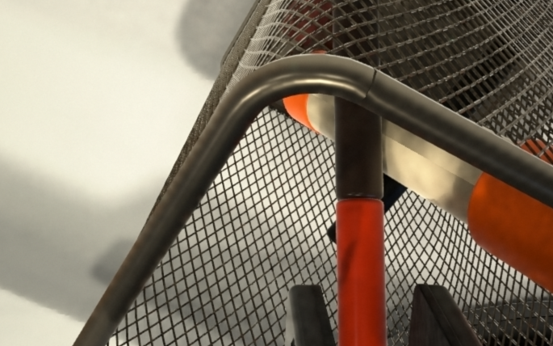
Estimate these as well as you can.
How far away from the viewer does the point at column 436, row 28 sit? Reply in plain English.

About 21.5 cm.

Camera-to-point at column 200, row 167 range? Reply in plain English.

Its depth is about 11.4 cm.

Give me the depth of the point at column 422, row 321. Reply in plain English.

16.1 cm from the camera.

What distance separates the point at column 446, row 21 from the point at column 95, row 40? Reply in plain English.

approx 9.7 cm

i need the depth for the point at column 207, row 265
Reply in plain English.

The depth is 28.5 cm.

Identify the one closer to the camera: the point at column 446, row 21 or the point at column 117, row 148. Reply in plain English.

The point at column 446, row 21 is in front.

